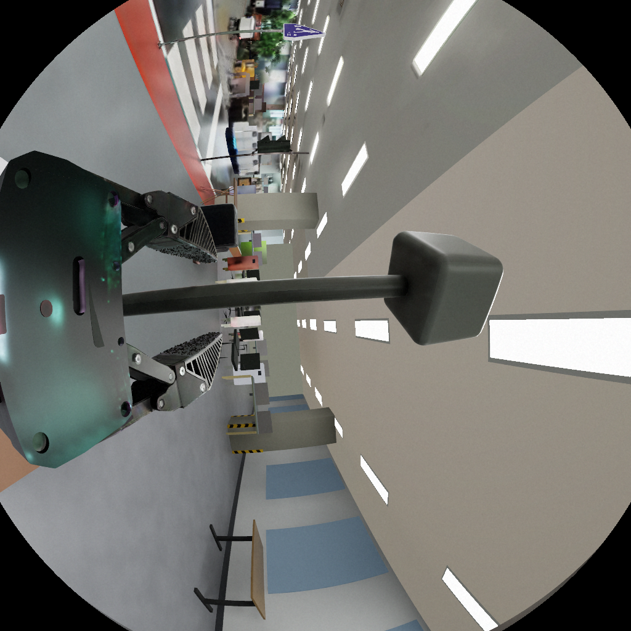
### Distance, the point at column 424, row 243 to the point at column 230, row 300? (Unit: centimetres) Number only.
14.9

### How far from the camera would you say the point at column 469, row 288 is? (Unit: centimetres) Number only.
16.4

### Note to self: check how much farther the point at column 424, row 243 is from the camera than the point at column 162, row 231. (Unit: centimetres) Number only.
7.2

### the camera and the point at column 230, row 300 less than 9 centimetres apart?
No.

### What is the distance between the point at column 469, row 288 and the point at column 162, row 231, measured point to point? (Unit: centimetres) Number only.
20.1

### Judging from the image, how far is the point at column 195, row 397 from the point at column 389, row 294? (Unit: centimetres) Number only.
15.6

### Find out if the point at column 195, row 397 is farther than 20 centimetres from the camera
No.

